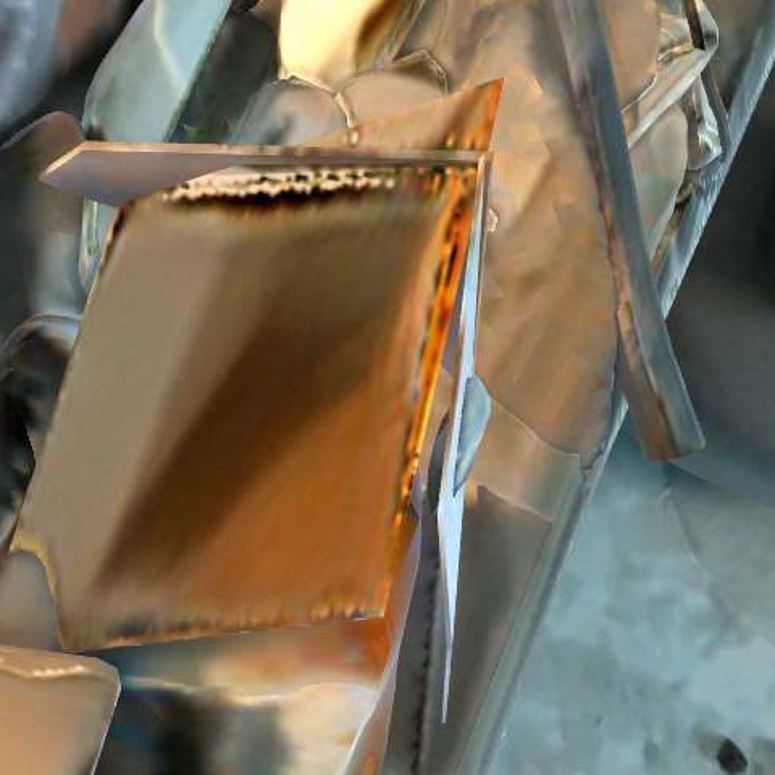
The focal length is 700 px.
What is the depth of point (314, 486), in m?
0.16
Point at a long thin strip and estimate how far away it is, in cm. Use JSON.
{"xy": [670, 420], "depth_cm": 22.7}
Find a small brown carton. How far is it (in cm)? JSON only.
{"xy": [207, 423], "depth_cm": 16.1}
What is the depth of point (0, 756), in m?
0.14
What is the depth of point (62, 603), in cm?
17.2
